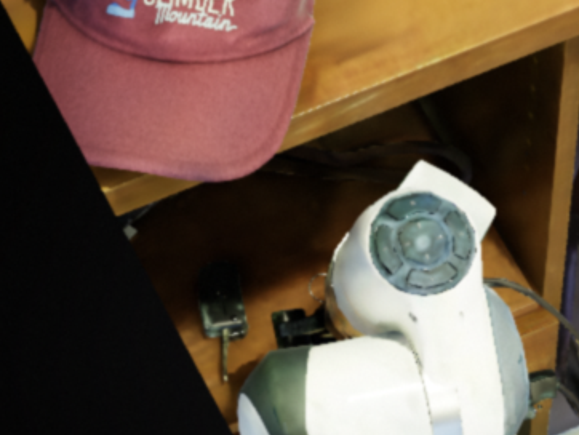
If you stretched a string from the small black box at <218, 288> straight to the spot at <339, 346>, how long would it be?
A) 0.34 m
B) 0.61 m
A
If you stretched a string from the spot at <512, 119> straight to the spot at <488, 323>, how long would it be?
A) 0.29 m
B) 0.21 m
A
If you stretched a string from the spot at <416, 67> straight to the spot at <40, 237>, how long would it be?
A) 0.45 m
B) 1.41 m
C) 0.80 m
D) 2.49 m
B
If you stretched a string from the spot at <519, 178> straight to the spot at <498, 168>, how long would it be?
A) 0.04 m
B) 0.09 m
A
